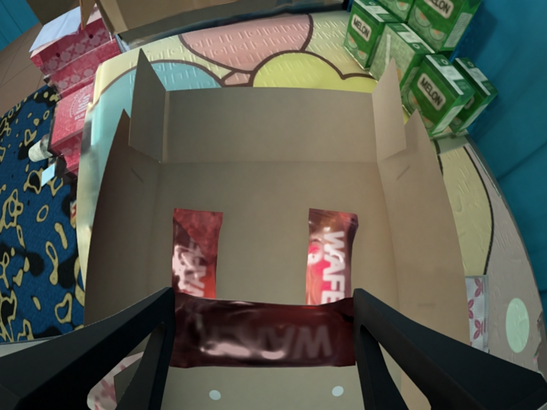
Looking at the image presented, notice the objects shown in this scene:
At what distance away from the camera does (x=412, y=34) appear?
19.5cm

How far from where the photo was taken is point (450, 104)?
0.18 m

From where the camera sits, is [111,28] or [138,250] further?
[111,28]

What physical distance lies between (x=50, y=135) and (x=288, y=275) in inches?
22.88

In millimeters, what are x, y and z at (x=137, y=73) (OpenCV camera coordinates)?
(-84, -81, 132)

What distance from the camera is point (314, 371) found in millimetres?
157

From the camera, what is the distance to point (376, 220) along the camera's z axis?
0.20 meters

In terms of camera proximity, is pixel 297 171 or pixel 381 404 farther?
pixel 297 171

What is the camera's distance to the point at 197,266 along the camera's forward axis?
0.17 m

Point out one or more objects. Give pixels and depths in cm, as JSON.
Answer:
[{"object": "wafer packet", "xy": [246, 325], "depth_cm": 8.7}, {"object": "drink carton", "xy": [440, 91], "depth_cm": 18.7}]

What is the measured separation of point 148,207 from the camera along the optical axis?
18.5 cm

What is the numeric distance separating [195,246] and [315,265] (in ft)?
0.28

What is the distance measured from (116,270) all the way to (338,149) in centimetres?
19.2

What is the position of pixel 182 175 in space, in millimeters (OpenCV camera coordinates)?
(-75, -25, 207)

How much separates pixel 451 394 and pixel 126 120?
194mm

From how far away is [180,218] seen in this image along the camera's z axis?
184 mm

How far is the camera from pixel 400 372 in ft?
0.50

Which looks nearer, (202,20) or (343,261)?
(343,261)
